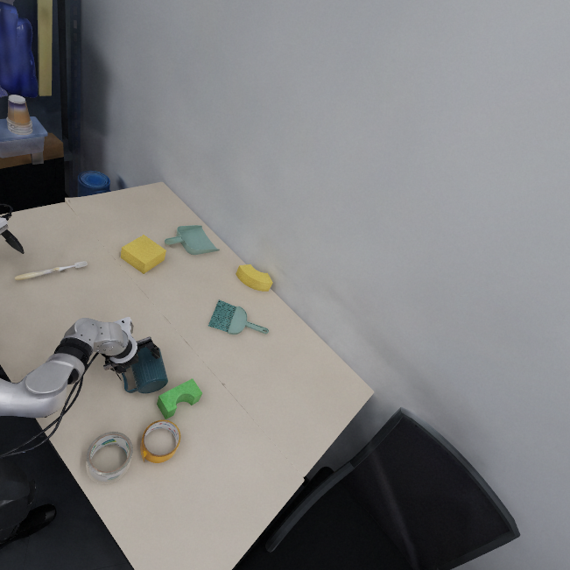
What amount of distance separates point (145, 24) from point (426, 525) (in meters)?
1.928

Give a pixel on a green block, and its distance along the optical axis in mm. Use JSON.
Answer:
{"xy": [172, 397], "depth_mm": 959}

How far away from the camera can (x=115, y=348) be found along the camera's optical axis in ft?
2.635

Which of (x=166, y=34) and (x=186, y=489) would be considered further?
(x=166, y=34)

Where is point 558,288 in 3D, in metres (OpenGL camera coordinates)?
(0.602, -0.007, -0.814)

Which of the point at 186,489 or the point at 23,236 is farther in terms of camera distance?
the point at 23,236

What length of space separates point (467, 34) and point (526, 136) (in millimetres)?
241

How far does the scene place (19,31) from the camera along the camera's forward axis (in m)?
1.400

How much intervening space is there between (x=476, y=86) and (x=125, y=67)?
1344 mm

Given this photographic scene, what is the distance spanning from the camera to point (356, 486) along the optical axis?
1.282 meters

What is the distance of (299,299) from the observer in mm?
1342

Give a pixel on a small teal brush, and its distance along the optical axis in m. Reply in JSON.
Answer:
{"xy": [240, 313], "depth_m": 1.272}

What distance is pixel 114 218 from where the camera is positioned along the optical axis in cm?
136.3

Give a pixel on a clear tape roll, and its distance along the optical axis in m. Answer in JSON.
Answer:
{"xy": [96, 446], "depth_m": 0.840}

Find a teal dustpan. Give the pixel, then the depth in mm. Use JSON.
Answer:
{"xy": [189, 234], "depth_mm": 1451}

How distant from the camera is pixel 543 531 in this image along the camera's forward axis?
105.8cm

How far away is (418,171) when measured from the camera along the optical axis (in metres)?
0.912

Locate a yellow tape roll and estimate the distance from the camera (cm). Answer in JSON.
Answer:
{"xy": [154, 425], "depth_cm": 91.4}

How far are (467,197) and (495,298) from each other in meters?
0.256

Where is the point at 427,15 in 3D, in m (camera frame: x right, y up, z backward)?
(0.304, 0.575, -0.782)

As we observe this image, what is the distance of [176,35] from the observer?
1258 mm

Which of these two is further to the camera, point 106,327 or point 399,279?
point 399,279

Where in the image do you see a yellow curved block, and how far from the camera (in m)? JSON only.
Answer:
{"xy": [259, 280], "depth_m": 1.353}
